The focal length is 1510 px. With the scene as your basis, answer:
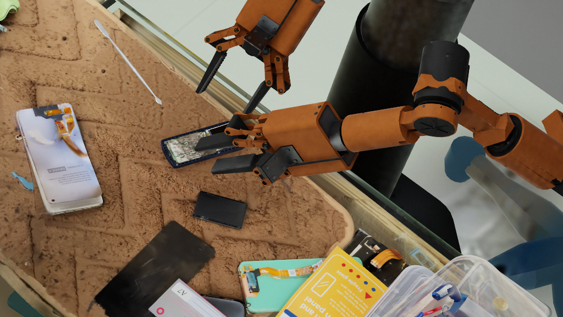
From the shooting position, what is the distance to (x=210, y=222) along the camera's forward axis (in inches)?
78.13

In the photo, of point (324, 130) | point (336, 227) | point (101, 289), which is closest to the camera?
point (324, 130)

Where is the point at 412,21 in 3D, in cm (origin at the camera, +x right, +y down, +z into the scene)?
(18.3, -19.2, 211.2)

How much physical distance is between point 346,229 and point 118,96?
36.3 centimetres

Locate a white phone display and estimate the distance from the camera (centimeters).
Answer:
(54, 150), 199.2 centimeters

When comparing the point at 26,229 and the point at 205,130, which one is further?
the point at 205,130

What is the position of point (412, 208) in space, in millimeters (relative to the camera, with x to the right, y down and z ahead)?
(241, 92, 2787)

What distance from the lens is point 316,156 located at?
5.820 feet

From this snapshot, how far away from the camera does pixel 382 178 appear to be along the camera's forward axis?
7.868 ft

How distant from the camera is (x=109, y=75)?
209.3cm

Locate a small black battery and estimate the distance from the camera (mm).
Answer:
(232, 212), 1996 mm

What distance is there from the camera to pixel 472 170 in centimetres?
328.1

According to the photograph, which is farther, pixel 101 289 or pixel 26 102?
pixel 26 102

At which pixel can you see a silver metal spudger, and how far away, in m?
(157, 100), 2.082 m

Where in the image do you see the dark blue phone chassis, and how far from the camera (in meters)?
(191, 162), 2.025 meters

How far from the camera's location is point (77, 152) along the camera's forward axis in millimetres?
1998

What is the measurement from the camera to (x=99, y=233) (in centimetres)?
193.9

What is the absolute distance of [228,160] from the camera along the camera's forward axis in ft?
6.182

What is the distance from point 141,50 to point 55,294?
0.419 metres

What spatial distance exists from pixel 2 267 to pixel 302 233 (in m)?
0.397

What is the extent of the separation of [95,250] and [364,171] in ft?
1.935
